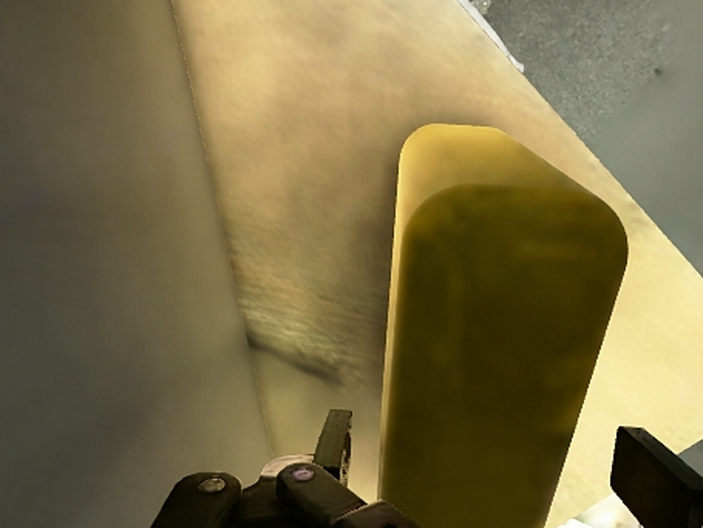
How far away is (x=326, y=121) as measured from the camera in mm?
262

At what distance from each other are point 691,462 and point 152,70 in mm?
1793

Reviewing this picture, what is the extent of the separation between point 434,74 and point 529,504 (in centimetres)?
20.1

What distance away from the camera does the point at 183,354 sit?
0.748 ft

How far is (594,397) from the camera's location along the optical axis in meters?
0.312

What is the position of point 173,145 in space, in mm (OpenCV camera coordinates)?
(-83, -55, 236)

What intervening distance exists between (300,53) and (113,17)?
8.6 cm

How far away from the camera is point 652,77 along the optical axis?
3.368 feet

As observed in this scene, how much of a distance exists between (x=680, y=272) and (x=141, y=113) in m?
0.296

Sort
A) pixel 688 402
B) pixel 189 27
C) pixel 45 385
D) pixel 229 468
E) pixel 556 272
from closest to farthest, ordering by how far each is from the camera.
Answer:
pixel 556 272
pixel 45 385
pixel 189 27
pixel 229 468
pixel 688 402

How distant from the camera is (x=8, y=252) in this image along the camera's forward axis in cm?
13.6

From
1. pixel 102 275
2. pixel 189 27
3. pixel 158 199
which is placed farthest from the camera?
pixel 189 27

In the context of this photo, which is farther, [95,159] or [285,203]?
[285,203]

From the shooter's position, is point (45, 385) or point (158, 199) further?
point (158, 199)

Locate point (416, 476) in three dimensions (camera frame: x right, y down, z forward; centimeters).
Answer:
(2.0, 6.6, 14.3)

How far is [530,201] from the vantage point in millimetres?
116

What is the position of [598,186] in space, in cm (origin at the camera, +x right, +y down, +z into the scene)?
(13.6, -4.2, 26.0)

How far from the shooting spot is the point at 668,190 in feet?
3.635

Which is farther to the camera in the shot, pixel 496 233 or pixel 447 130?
pixel 447 130

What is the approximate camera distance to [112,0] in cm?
19.6

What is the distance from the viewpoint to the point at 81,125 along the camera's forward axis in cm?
17.1

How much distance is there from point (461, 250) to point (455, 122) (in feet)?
0.529

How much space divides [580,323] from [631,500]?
0.201 feet
